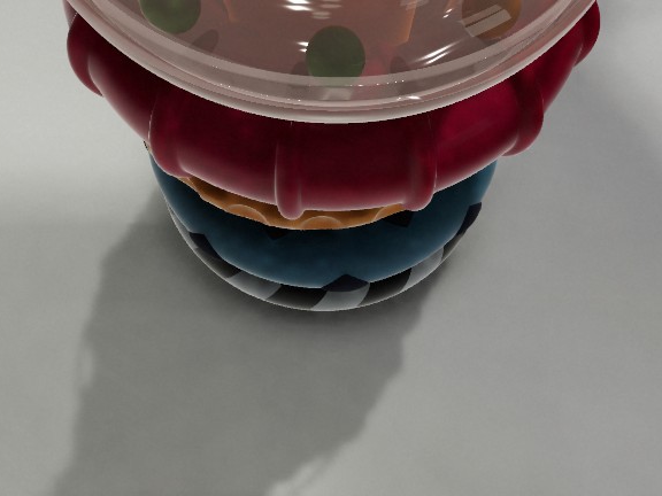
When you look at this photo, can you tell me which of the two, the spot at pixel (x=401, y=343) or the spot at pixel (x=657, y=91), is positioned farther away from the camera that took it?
the spot at pixel (x=657, y=91)

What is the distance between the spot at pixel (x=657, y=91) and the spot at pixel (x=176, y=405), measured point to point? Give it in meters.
0.206 m

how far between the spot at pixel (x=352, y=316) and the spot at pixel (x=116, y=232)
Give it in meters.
0.084 m

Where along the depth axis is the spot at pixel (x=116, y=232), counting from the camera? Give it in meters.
0.170 m

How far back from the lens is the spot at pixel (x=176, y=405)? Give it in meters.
0.156 m

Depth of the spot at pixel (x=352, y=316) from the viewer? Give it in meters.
0.163 m

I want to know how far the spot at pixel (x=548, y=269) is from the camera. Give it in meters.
0.167 m

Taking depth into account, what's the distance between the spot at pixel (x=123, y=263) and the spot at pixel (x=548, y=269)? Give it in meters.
0.143 m

